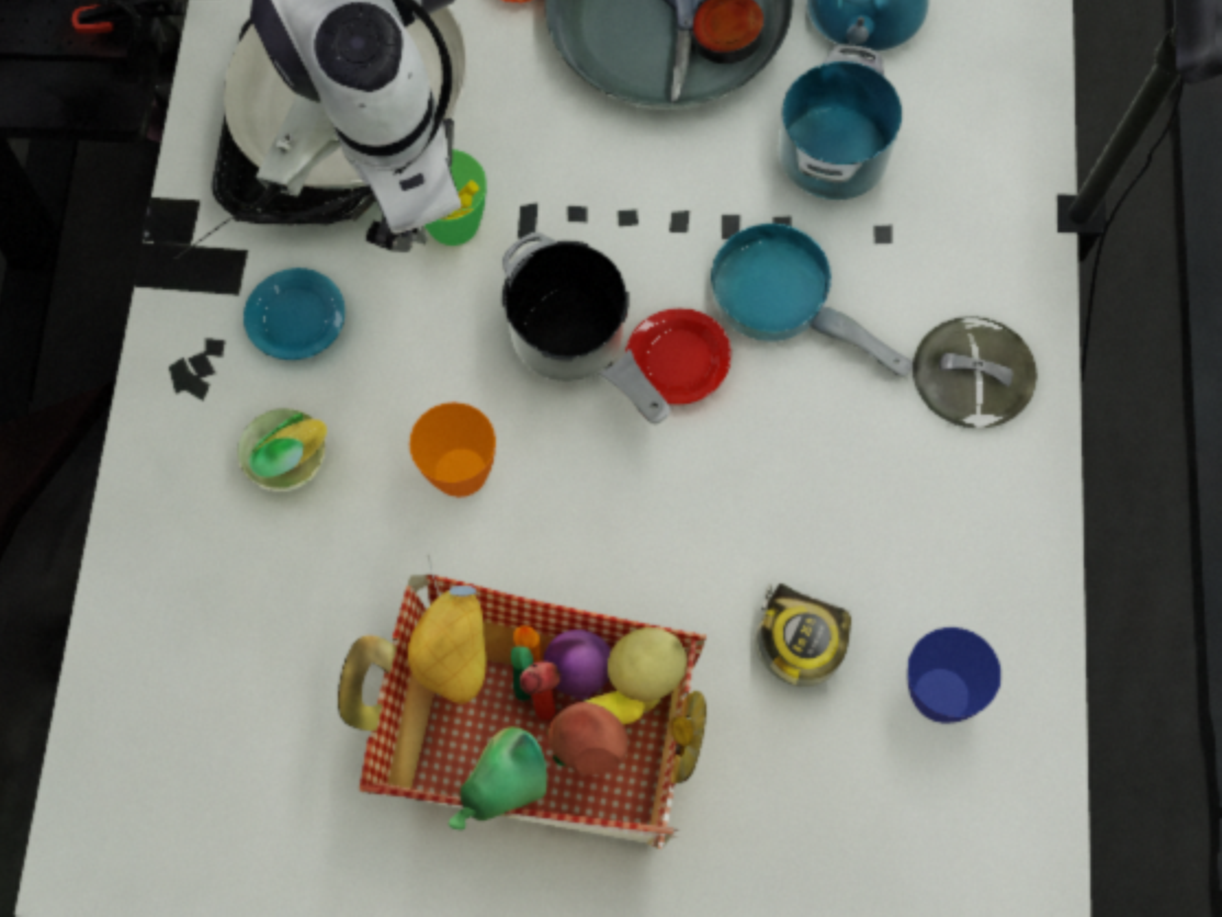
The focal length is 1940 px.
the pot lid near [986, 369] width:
0.1 meters.
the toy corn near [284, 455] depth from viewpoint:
1.8 meters.
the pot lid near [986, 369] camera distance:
1.8 meters.
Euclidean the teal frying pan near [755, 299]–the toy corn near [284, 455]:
0.5 meters.
